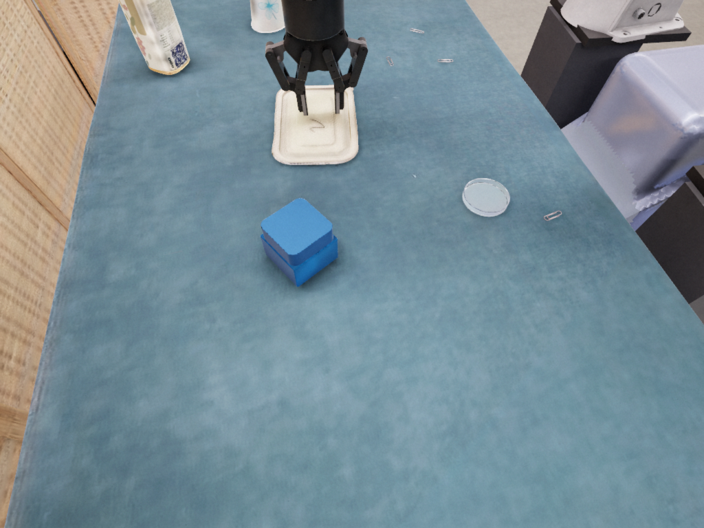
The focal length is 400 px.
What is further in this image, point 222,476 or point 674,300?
point 674,300

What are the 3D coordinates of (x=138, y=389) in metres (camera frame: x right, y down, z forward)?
(-0.212, 0.125, 0.393)

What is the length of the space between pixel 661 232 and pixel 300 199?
551 millimetres

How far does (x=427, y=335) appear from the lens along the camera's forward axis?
42.6cm

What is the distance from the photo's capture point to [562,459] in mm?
363

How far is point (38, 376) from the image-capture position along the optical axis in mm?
398

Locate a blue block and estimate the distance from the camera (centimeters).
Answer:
(298, 245), 41.5 centimeters

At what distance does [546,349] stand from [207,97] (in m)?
0.613

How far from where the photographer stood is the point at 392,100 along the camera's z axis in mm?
644

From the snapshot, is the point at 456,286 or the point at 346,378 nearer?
the point at 346,378

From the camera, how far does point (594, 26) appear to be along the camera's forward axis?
2.418 ft

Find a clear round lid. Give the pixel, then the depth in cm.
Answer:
[474,192], 53.5 cm

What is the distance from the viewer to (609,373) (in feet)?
1.331

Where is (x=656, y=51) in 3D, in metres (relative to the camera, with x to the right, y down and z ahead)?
(0.519, -0.362, 0.675)

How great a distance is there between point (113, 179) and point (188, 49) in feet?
1.059

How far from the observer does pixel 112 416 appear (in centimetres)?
37.8

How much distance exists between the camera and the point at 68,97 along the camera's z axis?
3.652 feet

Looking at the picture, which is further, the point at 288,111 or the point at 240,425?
the point at 288,111

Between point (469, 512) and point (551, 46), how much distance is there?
878 mm
